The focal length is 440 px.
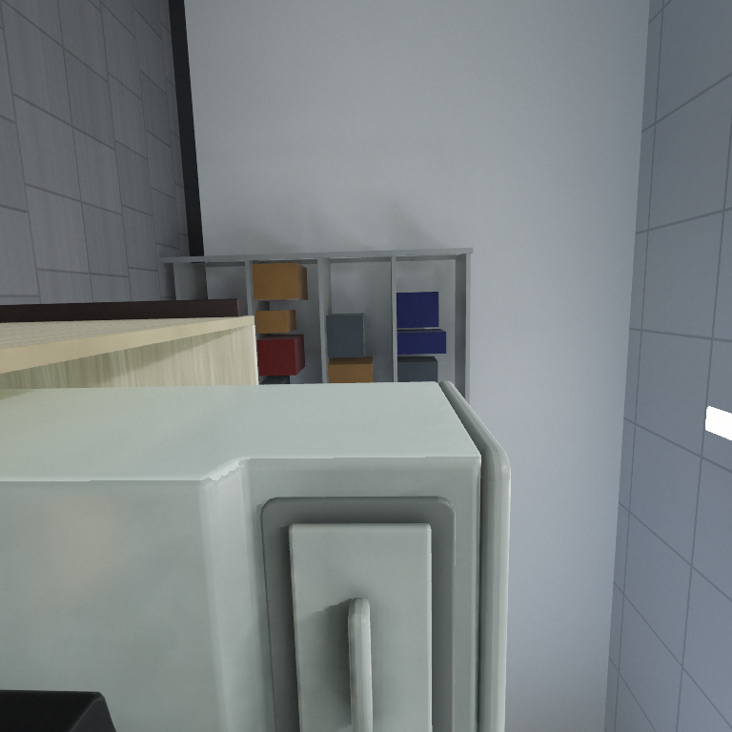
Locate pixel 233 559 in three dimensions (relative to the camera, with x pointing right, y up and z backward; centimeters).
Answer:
(-4.6, -6.7, -15.3)

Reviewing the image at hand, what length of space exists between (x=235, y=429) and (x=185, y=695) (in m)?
0.095

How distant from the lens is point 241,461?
0.157m

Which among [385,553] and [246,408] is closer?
[385,553]

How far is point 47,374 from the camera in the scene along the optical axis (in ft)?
1.738

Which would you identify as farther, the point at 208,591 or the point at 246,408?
the point at 246,408

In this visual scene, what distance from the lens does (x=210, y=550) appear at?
144 mm

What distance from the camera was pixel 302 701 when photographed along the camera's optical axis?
0.162 meters

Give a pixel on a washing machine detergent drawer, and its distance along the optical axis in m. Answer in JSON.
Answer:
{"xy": [375, 615], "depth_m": 0.156}

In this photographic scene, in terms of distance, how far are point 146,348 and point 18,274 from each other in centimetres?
147.5

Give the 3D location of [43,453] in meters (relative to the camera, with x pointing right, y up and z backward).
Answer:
(-0.123, -0.033, -0.168)

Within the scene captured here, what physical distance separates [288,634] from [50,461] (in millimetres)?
107

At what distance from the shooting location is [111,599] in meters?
0.147

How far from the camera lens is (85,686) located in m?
0.153

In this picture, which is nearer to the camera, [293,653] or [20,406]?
[293,653]

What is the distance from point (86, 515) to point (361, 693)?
10.8 centimetres

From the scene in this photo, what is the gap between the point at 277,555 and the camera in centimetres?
15.8

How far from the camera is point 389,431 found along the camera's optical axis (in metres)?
0.184
